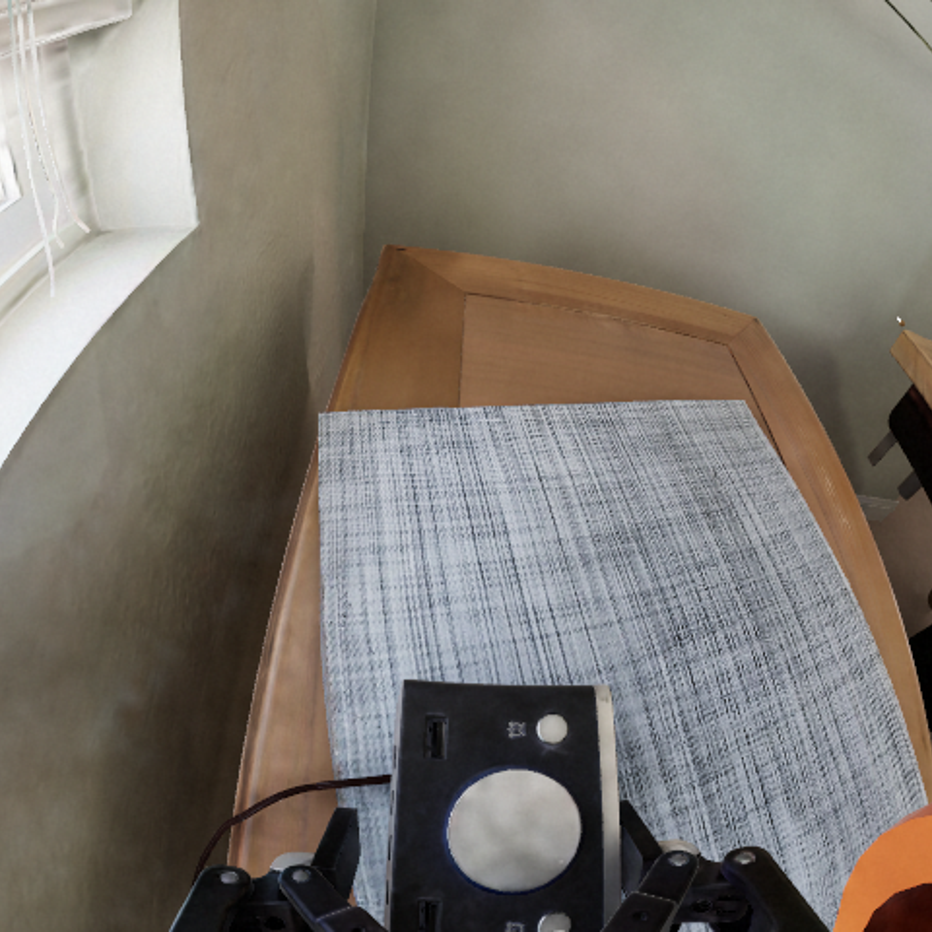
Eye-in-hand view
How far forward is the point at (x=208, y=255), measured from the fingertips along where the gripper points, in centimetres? Estimated 7.0 centimeters.
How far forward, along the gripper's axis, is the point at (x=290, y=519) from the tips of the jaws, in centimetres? 36.4 centimeters or so.
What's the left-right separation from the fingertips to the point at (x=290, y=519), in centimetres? Close to 19.0 centimeters left.
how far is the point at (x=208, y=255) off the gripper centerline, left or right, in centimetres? 15.3 centimeters left, approximately.
